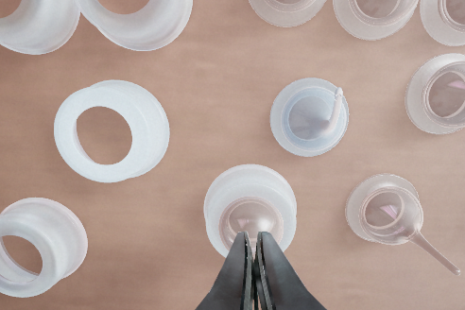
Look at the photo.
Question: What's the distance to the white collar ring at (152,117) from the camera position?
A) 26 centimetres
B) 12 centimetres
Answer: B) 12 centimetres

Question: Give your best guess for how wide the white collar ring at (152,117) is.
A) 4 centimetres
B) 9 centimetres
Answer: A) 4 centimetres

